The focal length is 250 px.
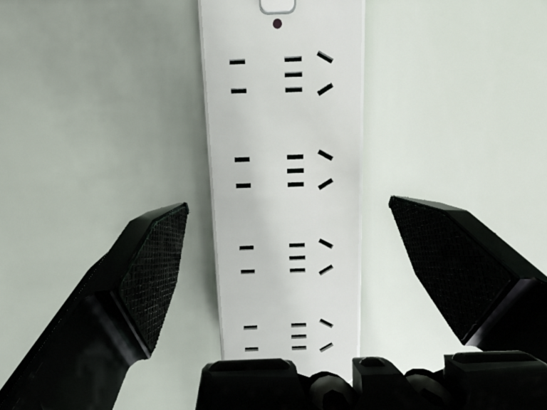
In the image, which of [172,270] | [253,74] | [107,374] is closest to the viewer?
[107,374]

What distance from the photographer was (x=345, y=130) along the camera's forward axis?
10.7cm

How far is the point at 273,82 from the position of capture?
104mm

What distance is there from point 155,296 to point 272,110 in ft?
0.269

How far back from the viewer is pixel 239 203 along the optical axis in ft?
0.361

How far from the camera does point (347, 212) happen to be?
11.2 centimetres

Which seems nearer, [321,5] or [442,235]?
[442,235]

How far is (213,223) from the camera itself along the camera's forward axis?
0.365 ft

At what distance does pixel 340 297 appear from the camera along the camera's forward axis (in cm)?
11.8

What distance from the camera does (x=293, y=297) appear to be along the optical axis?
0.117m

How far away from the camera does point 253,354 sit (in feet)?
0.395

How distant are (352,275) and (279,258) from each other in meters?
0.035

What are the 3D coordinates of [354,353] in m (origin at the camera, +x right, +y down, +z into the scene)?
(0.039, 0.072, 0.122)

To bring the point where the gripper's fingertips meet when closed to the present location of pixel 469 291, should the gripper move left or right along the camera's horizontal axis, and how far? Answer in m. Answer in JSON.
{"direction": "right", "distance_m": 0.046}

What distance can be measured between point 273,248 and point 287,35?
0.090 meters

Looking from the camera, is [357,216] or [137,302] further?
[357,216]

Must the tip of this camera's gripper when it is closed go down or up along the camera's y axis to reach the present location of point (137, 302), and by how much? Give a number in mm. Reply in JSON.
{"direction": "down", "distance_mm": 25}

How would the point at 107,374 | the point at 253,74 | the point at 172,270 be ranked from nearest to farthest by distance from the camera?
the point at 107,374 < the point at 172,270 < the point at 253,74

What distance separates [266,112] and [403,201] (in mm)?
65

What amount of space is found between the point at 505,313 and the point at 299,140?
0.084 metres

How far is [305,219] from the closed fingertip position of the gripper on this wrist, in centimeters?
1.4

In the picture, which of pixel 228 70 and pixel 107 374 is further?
pixel 228 70

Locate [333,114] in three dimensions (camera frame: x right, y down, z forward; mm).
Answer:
(26, -38, 106)

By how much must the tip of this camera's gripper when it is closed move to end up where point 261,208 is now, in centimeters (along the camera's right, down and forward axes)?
(-1.0, 0.2, 0.6)

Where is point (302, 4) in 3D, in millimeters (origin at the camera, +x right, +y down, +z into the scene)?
(12, -81, 100)

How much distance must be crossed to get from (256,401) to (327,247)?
9.6 cm

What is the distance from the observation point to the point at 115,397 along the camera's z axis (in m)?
0.059
